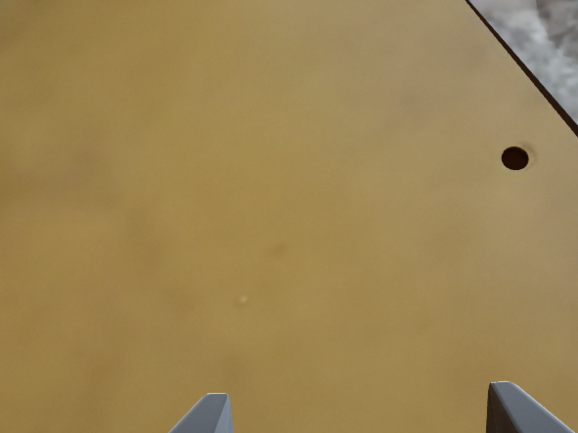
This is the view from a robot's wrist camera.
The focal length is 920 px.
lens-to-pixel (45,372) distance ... 26 centimetres
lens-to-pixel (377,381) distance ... 25 centimetres
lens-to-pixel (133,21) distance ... 31 centimetres
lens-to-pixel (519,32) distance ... 32 centimetres
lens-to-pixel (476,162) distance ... 27 centimetres
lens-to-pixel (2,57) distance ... 30 centimetres
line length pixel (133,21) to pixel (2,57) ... 4 centimetres
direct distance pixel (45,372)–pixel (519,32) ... 20 centimetres
